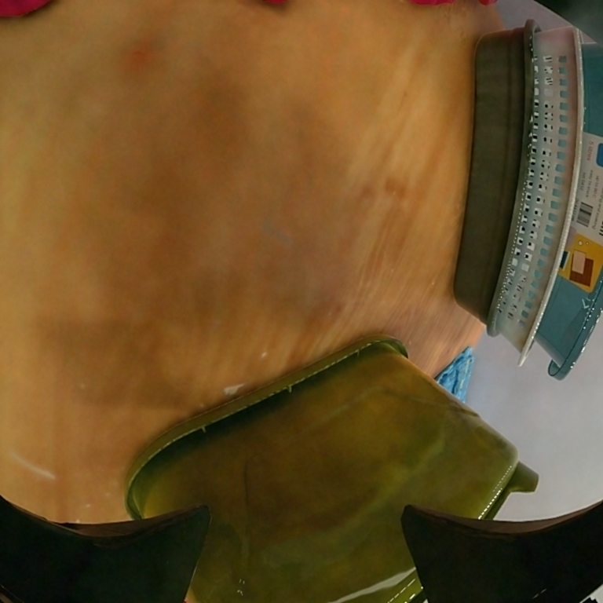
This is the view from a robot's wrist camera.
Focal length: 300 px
**Tell which is farther away: the spot at pixel (x=1, y=265) or the spot at pixel (x=238, y=56).**
The spot at pixel (x=238, y=56)

**How far from the camera would you say the spot at pixel (x=235, y=408) is (cm)?**
16.2 cm

**Does the spot at pixel (x=16, y=231) lie beyond 3 cm of the camera?**
Yep

